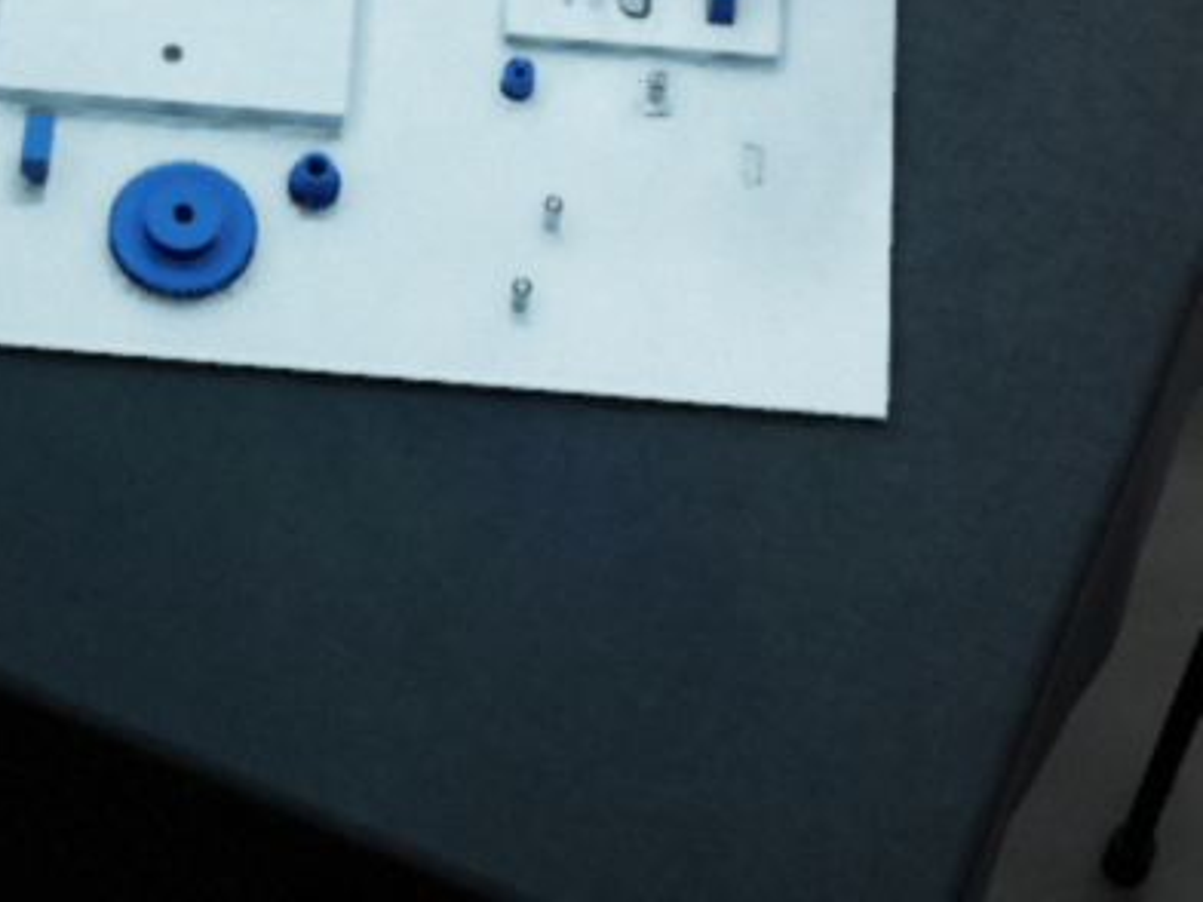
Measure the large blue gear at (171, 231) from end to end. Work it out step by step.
Physical size ≈ 6.2 cm
Edge pixels: (108, 231), (257, 231)
Size in the image = 257 - 108 = 149 px
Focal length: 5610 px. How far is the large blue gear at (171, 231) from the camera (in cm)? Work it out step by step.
Distance = focal length · physical size / size in the image = 5610 · 6.2 / 149 = 233.4 cm
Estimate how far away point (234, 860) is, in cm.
228.3
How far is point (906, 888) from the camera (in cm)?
221.5
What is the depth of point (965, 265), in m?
2.353
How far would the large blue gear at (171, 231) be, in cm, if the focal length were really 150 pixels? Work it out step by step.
Distance = focal length · physical size / size in the image = 150 · 6.2 / 149 = 6.2 cm
